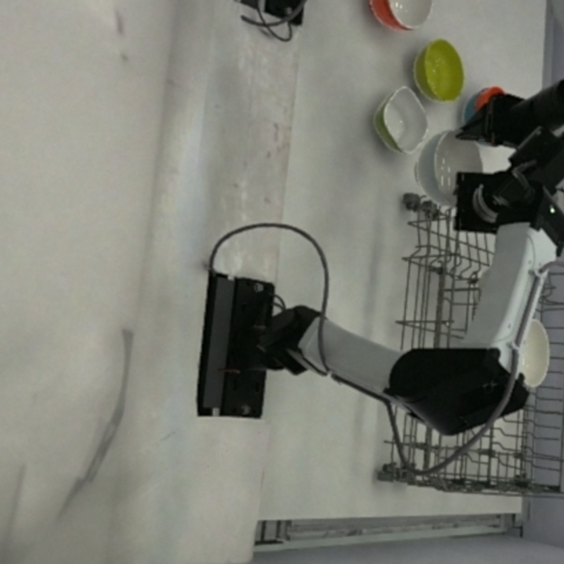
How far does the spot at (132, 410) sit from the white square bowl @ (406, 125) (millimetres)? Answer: 709 mm.
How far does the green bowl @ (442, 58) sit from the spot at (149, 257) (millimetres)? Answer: 730 mm.
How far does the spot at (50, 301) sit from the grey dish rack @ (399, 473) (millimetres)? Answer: 670 mm.
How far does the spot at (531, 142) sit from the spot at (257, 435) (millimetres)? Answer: 561 mm.
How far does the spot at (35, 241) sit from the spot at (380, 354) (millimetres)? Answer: 435 mm.
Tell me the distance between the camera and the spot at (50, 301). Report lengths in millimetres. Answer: 1072 mm.
